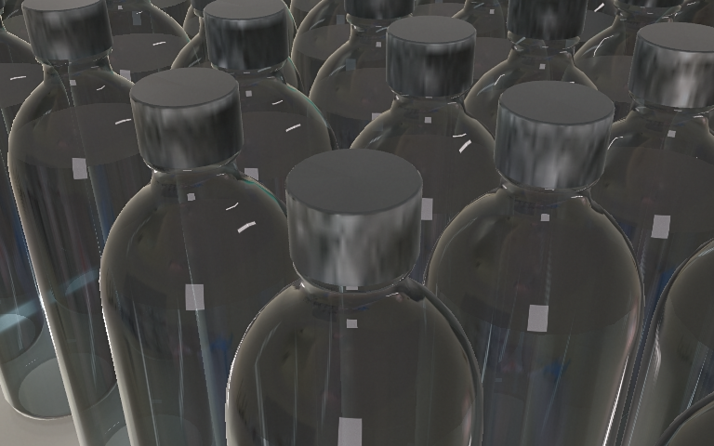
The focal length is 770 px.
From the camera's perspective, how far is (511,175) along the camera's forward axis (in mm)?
190

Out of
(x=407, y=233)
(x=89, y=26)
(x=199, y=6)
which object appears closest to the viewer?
(x=407, y=233)

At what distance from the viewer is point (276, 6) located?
25.8 cm

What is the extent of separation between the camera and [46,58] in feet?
0.87

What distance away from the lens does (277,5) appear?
0.26m

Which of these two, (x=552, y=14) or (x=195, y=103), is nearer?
(x=195, y=103)

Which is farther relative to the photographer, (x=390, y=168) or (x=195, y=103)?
(x=195, y=103)

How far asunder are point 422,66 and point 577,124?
67 millimetres

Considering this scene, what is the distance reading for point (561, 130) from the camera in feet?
0.58

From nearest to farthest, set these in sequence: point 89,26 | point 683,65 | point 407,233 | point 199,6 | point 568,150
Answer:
point 407,233 → point 568,150 → point 683,65 → point 89,26 → point 199,6

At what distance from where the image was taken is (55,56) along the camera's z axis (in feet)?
0.87

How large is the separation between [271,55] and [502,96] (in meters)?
0.10

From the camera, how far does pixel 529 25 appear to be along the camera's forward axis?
0.27 meters

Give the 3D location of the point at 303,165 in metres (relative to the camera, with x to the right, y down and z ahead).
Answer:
(-0.011, -0.012, 0.160)

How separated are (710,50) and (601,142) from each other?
60 millimetres

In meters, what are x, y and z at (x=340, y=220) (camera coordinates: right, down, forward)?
(-0.003, 0.000, 0.145)

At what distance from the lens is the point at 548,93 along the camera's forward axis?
193 millimetres

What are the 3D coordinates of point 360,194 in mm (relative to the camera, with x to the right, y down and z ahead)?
(1, -6, 150)

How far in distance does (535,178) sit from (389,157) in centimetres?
4.3

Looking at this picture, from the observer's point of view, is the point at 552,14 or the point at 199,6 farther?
the point at 199,6

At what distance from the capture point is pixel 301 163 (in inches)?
6.36

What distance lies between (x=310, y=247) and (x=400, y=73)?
0.335ft
